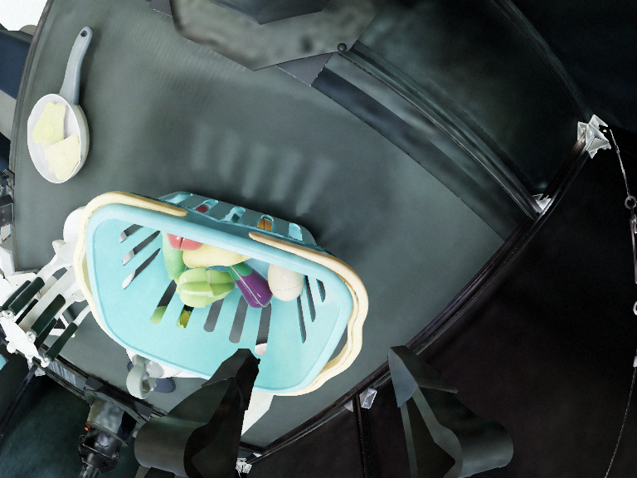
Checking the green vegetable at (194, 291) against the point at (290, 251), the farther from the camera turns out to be the green vegetable at (194, 291).
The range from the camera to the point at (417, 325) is 0.415 m.
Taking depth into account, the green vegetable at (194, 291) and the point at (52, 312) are 0.171 m apart.
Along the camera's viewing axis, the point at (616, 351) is 0.154 m out.
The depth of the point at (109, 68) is 0.226 m.
